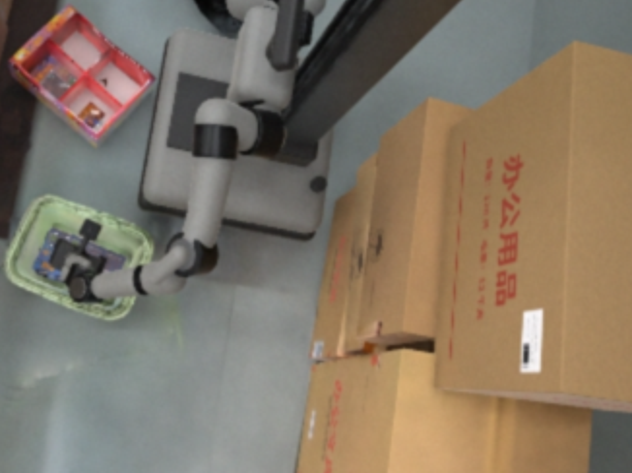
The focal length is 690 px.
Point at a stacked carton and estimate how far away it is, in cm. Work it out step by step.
Location: (384, 293)
Endpoints: (389, 344), (431, 96)
Size in pixels = sqrt((431 - 389)^2 + (344 - 96)^2) = 252 px
Actual size ≈ 52.6 cm
Depth = focal length * actual size / size in pixels = 690 * 52.6 / 252 = 144.0 cm
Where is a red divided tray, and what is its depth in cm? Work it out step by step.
Location: (64, 28)
Endpoints: (35, 35), (127, 114)
Size in pixels = sqrt((127 - 35)^2 + (114 - 35)^2) = 121 px
Actual size ≈ 30.8 cm
Depth = focal length * actual size / size in pixels = 690 * 30.8 / 121 = 175.6 cm
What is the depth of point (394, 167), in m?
1.555
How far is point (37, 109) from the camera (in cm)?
187.7
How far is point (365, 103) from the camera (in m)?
2.099
